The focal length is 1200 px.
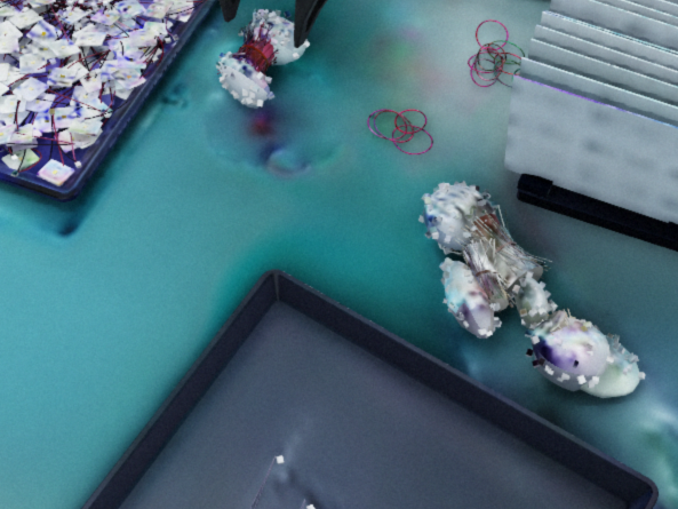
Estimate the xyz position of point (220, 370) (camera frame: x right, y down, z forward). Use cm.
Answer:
(-8.7, 8.5, 90.0)

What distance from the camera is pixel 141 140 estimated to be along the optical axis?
1.031 meters

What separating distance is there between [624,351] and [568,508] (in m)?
0.134

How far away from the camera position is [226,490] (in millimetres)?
848

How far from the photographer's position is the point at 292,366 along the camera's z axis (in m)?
0.903

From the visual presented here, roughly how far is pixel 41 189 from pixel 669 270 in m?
0.506

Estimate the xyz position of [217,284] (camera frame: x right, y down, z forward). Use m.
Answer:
(-0.093, 0.023, 0.950)

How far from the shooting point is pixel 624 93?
871 millimetres

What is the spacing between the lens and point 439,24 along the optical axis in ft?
3.648

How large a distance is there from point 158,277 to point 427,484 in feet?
0.883

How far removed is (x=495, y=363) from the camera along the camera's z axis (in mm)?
909

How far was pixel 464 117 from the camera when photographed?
104.8cm

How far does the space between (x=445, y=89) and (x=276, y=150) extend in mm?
163

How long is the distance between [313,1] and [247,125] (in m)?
0.128

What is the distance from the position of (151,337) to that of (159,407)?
0.235ft

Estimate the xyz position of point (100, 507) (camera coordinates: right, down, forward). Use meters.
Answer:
(-0.160, 0.170, 0.832)

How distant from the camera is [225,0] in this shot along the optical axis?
102.3 centimetres

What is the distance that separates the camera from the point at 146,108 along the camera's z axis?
105.1 cm
